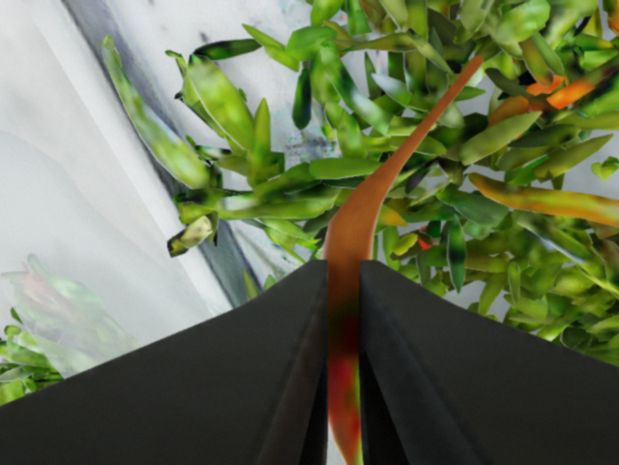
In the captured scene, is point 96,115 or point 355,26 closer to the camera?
point 355,26

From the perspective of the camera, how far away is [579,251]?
0.225m

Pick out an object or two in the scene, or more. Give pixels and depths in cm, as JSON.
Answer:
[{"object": "green chili", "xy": [191, 167], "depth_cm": 23.4}]

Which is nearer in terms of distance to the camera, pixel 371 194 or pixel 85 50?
pixel 371 194

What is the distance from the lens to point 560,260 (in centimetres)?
23.8

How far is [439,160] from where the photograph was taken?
0.227 metres

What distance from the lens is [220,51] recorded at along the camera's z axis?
222 mm

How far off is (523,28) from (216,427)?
0.176 metres

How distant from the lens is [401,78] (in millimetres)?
218

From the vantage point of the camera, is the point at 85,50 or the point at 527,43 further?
the point at 85,50

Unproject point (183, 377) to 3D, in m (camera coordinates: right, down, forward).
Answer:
(-0.008, 0.009, 0.041)

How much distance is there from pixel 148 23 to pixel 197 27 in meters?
0.019

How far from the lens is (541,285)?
0.246m

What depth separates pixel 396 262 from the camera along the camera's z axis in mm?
256

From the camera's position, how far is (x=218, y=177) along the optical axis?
0.821 ft

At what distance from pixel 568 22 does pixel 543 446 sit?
7.19 inches

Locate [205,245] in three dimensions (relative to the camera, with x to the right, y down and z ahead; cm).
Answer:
(-4.2, 0.5, 26.2)

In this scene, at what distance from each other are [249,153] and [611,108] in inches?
4.67
